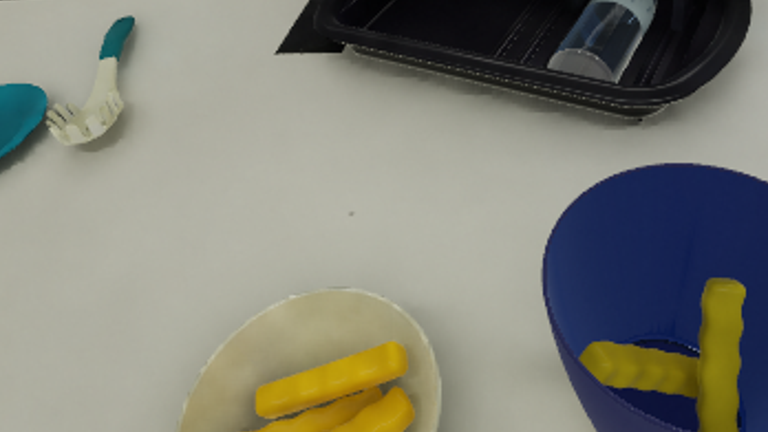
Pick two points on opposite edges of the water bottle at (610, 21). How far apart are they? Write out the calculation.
Physical size ≈ 3.5 cm
Opposite edges: (585, 7), (640, 39)
Size in the image = √((640 - 585)² + (39 - 7)²) = 64 px
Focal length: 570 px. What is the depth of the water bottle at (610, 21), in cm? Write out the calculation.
Distance = focal length × physical size / size in the image = 570 × 3.5 / 64 = 31.2 cm
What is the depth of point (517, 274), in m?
0.243
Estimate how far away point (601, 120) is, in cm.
30.3
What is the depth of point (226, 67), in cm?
39.1
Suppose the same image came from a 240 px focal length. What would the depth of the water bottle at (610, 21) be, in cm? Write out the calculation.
Distance = focal length × physical size / size in the image = 240 × 3.5 / 64 = 13.1 cm
